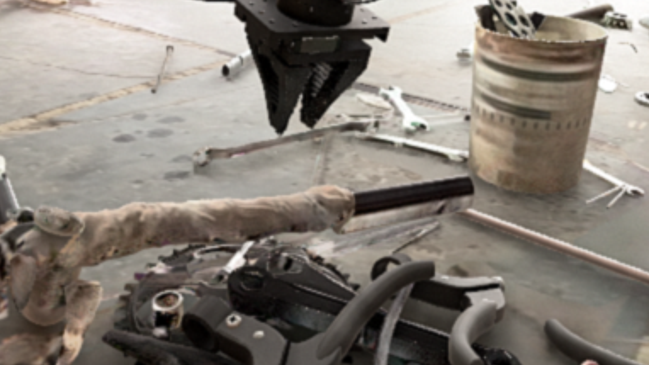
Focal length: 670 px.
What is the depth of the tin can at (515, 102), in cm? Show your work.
Physical size ~ 11.2 cm
Endpoints: (471, 100), (594, 106)
Size in the image = sqrt((594 - 471)**2 + (106 - 100)**2) = 123 px
Distance = focal length * physical size / size in the image = 670 * 11.2 / 123 = 61.0 cm
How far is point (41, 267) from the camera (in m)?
0.391
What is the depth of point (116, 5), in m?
1.423
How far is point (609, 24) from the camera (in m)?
1.327
